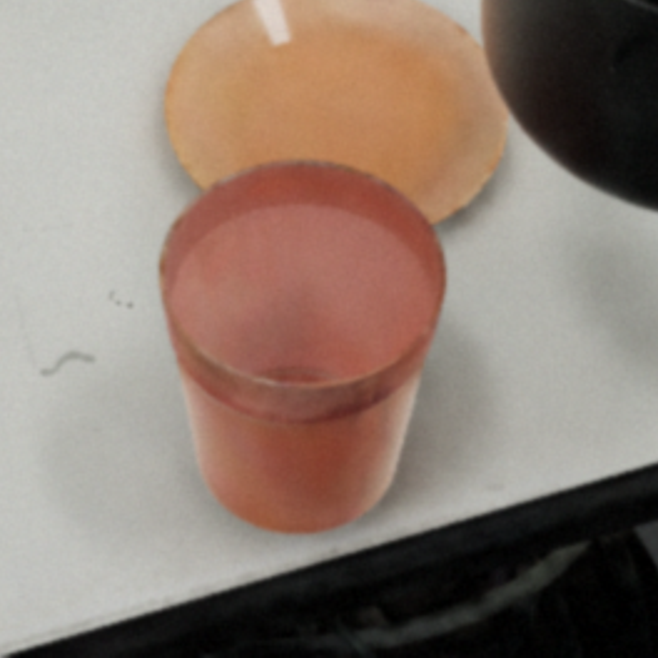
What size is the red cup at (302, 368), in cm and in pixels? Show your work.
Physical span ≈ 10.3 cm
Edges: (302, 159), (302, 532)
Apparent span = 532 - 159 = 373 px
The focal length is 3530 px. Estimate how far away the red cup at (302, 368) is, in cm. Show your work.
Depth = focal length × physical span / apparent span = 3530 × 10.3 / 373 = 97.5 cm
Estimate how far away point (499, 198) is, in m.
1.053
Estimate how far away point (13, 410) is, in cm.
99.3
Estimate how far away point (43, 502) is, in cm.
97.4
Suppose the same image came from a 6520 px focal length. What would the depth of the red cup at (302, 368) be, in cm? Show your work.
Depth = focal length × physical span / apparent span = 6520 × 10.3 / 373 = 180.0 cm
